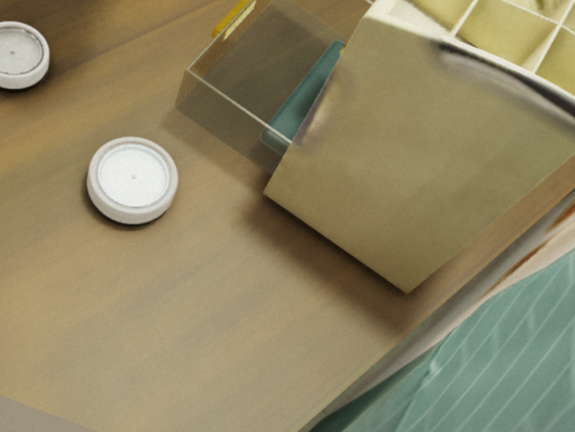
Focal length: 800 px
Of the white round jar at 145,185 and the beige storage box at 484,110, the lower depth value goes to the beige storage box.
The beige storage box at 484,110 and the white round jar at 145,185 are 29 centimetres apart.
Going straight from the spot at 401,326 to the spot at 230,372 covers 16 centimetres.
Seen from the camera, the spot at 461,319 lies at a depth of 69 centimetres.
The spot at 401,326 has a depth from the camera of 69 centimetres.
From where the picture was taken, the spot at 441,230 is about 60 centimetres away.
